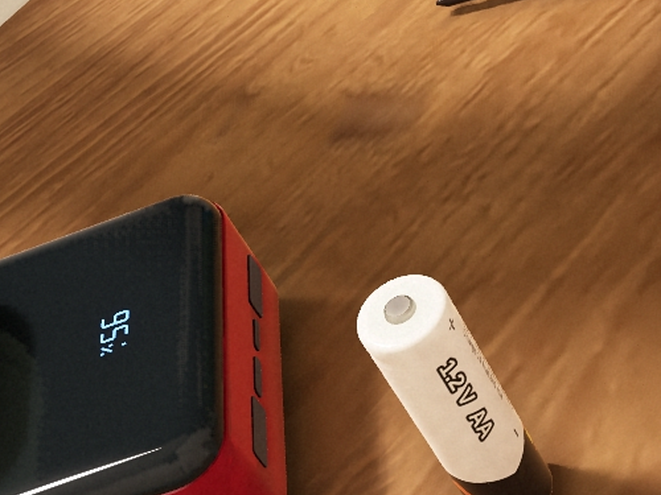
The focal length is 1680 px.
whether the spot at pixel [312, 16] is farther from the viewer than the spot at pixel [291, 479]
Yes

which is nearer, the spot at pixel [132, 168] or the spot at pixel [181, 217]
spot at pixel [181, 217]

The spot at pixel [481, 264] — depth? [centimeters]
31.4

What's the straight distance from the spot at pixel [584, 57] over to the spot at pixel [291, 479]? [centimeters]
10.7

What's the depth of the spot at pixel [180, 148] in this frame? [centimeters]
37.6

How far does the spot at pixel [584, 57] lie from the point of view of this shot? [centimeters]
34.1

